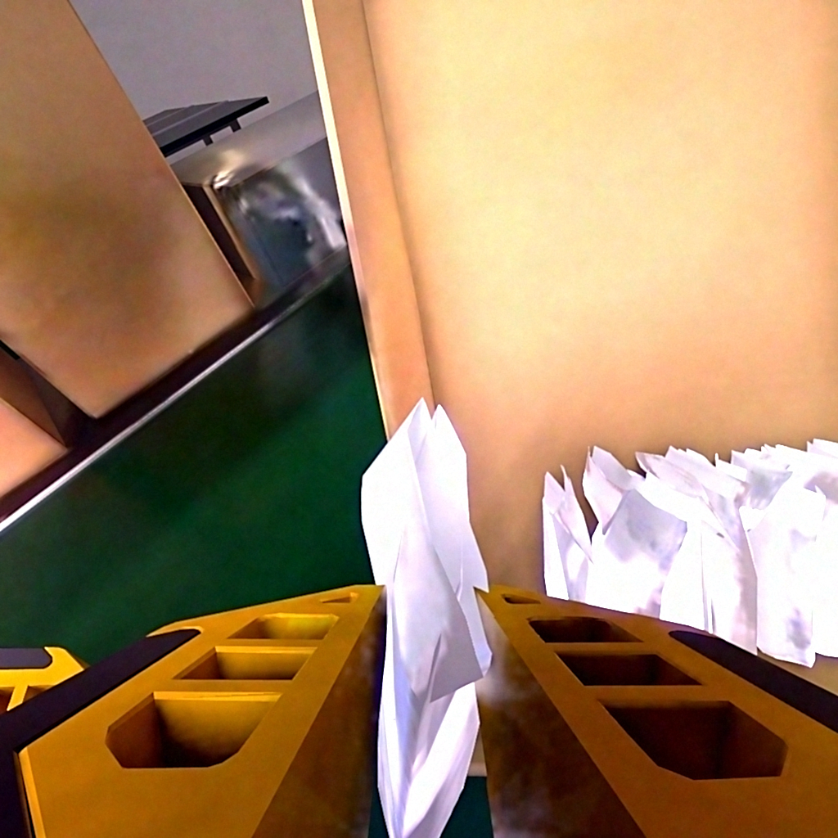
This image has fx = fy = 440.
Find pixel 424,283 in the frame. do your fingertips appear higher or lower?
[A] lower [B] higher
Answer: A
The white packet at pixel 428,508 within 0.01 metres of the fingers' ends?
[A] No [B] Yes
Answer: A
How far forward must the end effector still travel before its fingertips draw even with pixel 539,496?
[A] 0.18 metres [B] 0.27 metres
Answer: A
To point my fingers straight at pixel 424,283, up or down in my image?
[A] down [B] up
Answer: B
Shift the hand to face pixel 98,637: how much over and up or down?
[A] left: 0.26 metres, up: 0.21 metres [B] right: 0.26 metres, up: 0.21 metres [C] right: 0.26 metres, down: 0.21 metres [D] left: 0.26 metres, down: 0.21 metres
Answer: D
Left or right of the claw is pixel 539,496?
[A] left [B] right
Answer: B
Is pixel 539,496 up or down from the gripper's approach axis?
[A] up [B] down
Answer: B
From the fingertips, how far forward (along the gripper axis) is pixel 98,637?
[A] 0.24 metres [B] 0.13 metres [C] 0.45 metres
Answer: A
